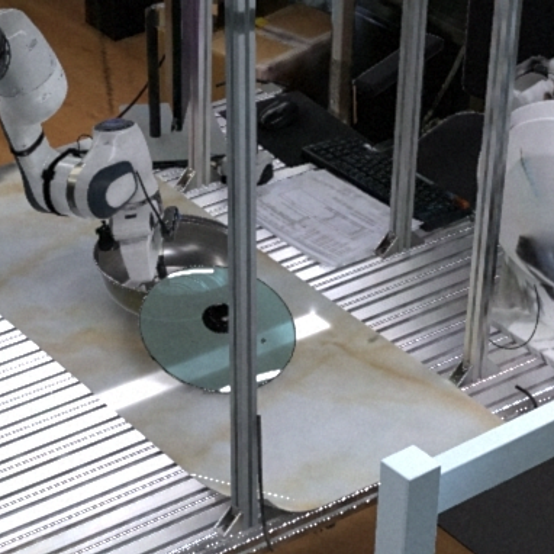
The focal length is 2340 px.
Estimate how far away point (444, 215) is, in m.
4.314
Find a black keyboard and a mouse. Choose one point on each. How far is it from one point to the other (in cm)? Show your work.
Black keyboard: pixel (363, 163), depth ≈ 445.6 cm
Mouse: pixel (277, 110), depth ≈ 460.0 cm
Gap across the image ≈ 20.3 cm
Depth gap = 460.0 - 445.6 = 14.4 cm
Total distance = sqrt(gap across the image^2 + depth gap^2) = sqrt(20.3^2 + 14.4^2) = 24.9 cm
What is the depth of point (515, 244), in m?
3.931
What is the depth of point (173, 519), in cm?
354.8
